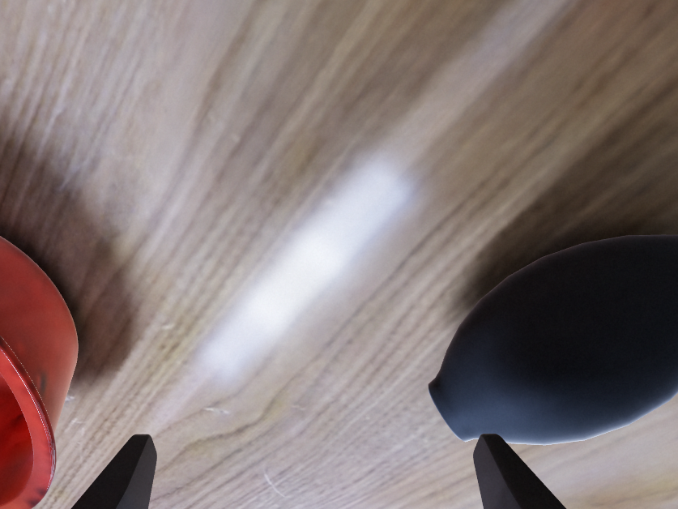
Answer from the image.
| point 15,95 distance to camera | 15.9cm |
| depth order point 114,410 vs the black air blower bulb at 615,314 - farther | point 114,410 |
| point 428,181 vs point 530,489 nearer camera | point 530,489 |
| point 352,108 observed depth | 14.6cm |
| depth at point 283,403 | 20.8cm |
| distance from point 530,489 to the black air blower bulb at 615,314 | 5.2cm |
| line length point 283,403 to point 352,108 | 14.1cm |
| true distance point 114,410 to point 428,181 | 20.8cm |
